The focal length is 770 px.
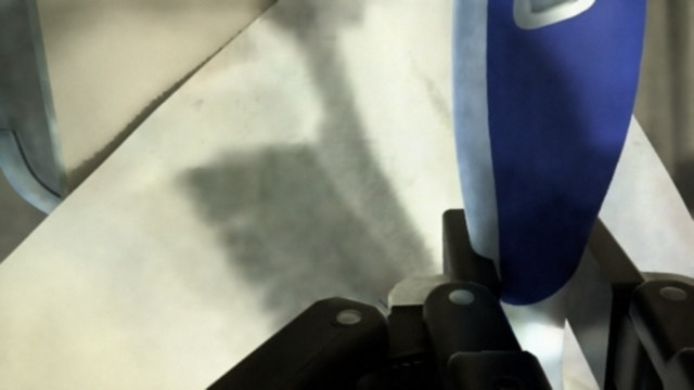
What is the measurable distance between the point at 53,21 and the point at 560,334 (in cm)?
22.3

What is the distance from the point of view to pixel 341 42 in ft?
0.97

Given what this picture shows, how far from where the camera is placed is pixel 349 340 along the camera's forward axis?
0.371 ft

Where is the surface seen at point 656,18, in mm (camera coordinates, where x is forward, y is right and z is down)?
(311, 125, -71)

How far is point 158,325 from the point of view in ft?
1.03

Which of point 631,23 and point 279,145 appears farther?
point 279,145

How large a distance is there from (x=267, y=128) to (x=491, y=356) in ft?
0.71

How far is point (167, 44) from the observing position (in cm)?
29.6

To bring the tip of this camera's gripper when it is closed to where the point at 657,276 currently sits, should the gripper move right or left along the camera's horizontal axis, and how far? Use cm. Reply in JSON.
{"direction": "right", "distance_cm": 1.9}

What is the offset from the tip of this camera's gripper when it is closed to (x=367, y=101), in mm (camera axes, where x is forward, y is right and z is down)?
(138, -29, -50)

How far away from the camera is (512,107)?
118mm

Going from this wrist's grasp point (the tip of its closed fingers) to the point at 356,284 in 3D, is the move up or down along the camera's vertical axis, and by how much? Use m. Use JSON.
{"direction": "down", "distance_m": 0.028}

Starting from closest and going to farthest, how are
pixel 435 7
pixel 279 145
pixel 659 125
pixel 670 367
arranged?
pixel 670 367
pixel 435 7
pixel 279 145
pixel 659 125

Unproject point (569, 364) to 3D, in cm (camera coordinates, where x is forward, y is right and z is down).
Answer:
(37.8, 11.0, 8.3)

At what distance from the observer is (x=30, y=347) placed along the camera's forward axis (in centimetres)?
31.0

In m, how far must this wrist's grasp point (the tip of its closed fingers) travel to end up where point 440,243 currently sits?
0.17

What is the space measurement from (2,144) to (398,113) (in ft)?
1.33

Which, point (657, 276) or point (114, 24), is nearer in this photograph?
point (657, 276)

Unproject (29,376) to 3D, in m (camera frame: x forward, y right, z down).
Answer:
(0.311, -0.128, 0.073)

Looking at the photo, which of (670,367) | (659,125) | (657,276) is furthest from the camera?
(659,125)

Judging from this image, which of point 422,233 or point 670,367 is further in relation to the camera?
point 422,233

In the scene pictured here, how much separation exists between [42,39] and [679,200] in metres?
0.25

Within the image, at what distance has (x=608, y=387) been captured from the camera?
0.449ft

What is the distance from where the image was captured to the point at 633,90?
0.389 feet

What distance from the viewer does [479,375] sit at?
0.315 ft

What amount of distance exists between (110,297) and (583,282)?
218mm

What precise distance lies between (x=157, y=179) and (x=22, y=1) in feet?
1.00
